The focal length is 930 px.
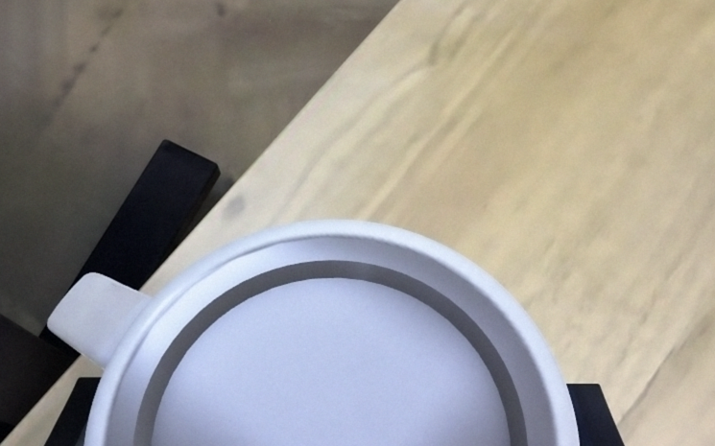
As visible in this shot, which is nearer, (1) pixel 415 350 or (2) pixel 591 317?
(1) pixel 415 350

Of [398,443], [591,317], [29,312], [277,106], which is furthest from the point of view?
[277,106]

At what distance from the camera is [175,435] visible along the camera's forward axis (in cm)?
12.6

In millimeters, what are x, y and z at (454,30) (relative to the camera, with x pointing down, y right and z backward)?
(-65, 33, -316)

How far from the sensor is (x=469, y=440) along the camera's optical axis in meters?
0.125

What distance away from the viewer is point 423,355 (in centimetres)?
13.0

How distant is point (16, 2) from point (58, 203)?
0.271 meters

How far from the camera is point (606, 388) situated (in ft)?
0.890

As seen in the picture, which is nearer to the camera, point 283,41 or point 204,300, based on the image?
point 204,300

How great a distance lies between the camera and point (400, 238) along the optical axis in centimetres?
13.5

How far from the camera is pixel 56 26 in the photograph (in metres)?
1.114

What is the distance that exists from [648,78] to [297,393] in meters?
0.219

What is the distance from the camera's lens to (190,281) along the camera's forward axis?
13.2 cm

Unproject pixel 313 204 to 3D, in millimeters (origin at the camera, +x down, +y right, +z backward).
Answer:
(-6, -14, -294)

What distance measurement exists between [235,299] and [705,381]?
0.187m

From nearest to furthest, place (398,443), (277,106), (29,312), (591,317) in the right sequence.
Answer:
(398,443)
(591,317)
(29,312)
(277,106)

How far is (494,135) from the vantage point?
301 millimetres

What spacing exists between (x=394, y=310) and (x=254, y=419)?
2.5 centimetres

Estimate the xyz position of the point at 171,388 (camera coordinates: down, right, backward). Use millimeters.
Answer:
(23, -26, -129)

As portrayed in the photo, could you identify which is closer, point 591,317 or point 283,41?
point 591,317

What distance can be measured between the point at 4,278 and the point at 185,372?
944 mm

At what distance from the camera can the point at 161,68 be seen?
3.578 feet

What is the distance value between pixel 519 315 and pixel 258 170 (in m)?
0.179
